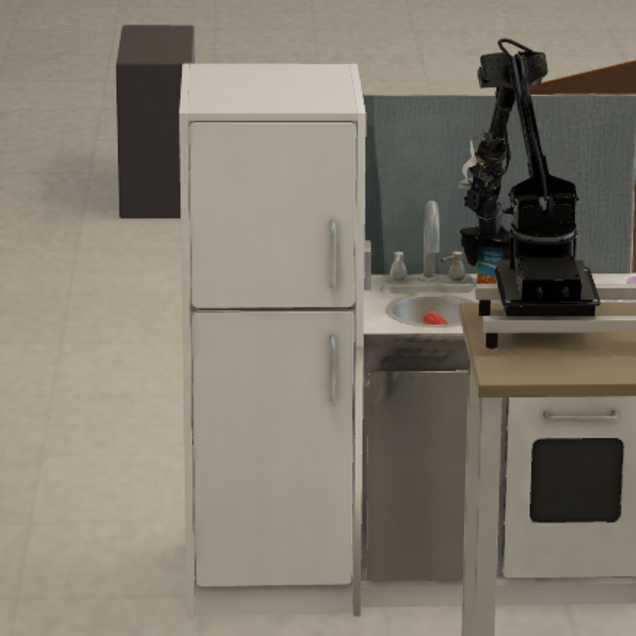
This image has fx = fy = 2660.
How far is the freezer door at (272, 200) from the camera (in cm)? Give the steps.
Physical size ≈ 30.6 cm
Opposite edges: (272, 121), (272, 307)
Size in pixels = 307 − 121 = 186 px
Distance from the camera = focal length × physical size ÷ size in pixels = 2660 × 30.6 ÷ 186 = 437.6 cm
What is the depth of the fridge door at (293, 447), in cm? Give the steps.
Physical size ≈ 25.7 cm
Opposite edges: (193, 447), (351, 447)
Size in pixels = 351 − 193 = 158 px
Distance from the camera = focal length × physical size ÷ size in pixels = 2660 × 25.7 ÷ 158 = 432.7 cm
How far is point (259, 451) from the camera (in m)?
4.342
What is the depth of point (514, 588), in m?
4.504
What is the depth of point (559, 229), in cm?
405.6
